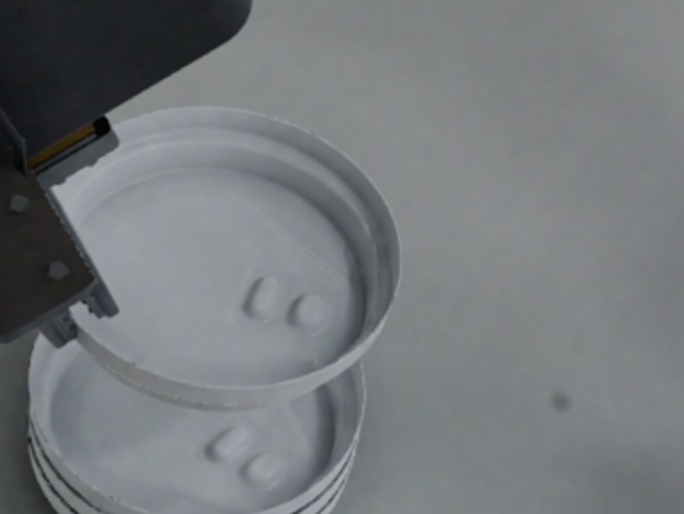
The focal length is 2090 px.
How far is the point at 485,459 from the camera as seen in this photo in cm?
61.7

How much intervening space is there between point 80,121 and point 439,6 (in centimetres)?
33.0

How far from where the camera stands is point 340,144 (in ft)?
2.282

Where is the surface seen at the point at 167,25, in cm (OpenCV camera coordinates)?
(-3.6, -4.7, 42.8)

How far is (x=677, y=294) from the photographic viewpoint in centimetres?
67.0

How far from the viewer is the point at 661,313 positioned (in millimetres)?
664

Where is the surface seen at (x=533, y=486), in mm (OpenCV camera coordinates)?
(56, 67, 612)

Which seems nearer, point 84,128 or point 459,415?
point 84,128

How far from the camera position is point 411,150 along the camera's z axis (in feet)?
2.291

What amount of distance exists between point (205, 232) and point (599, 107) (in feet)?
0.710

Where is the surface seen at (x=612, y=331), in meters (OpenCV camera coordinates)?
(0.085, 0.023, 0.656)

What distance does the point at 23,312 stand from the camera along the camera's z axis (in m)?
0.420

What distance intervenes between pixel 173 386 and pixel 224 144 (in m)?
0.087

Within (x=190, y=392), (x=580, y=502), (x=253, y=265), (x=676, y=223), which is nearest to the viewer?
(x=190, y=392)

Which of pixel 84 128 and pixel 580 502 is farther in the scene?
pixel 580 502

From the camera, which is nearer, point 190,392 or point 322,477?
point 190,392

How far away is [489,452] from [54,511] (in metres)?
0.129

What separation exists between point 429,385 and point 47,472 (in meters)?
0.127

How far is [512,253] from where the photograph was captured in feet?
2.208

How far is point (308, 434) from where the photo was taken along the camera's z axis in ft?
1.937

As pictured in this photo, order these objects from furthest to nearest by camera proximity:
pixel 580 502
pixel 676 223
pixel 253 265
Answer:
1. pixel 676 223
2. pixel 580 502
3. pixel 253 265

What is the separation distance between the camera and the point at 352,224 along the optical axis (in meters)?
0.556

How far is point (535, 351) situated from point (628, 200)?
0.077m
